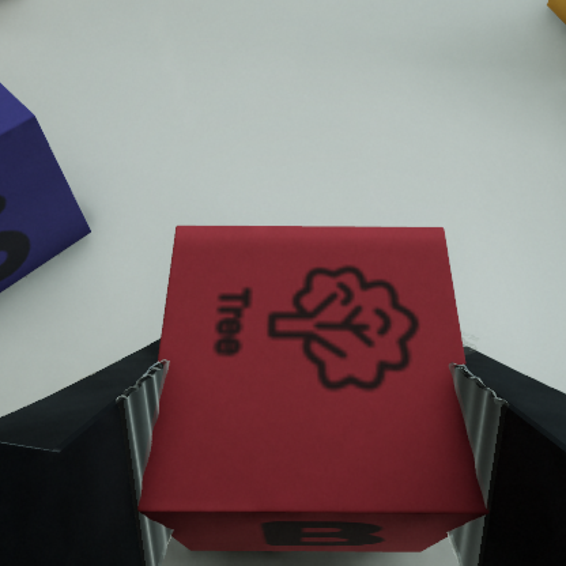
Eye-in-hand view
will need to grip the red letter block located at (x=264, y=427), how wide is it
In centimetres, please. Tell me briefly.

4.5 centimeters

